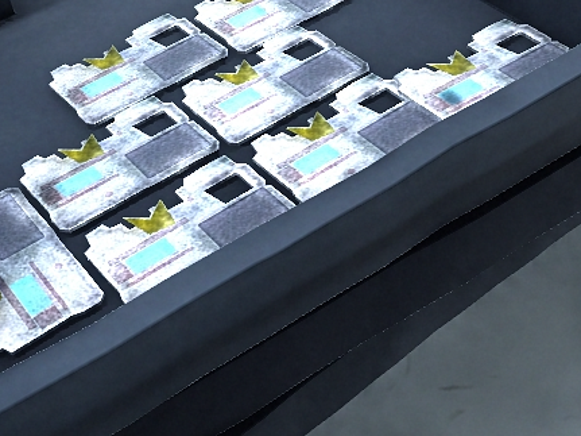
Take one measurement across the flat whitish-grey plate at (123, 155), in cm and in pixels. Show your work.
Real size ≈ 6.6 cm
Edges: (38, 202), (188, 121)
Apparent size = √((188 − 38)² + (202 − 121)²) = 170 px
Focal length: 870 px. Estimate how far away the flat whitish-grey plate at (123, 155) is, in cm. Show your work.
Distance = focal length × real size / apparent size = 870 × 6.6 / 170 = 33.8 cm
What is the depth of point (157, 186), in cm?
31.5
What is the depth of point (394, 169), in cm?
27.4
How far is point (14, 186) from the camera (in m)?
0.323
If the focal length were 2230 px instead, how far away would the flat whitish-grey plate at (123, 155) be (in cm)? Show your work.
Distance = focal length × real size / apparent size = 2230 × 6.6 / 170 = 86.6 cm
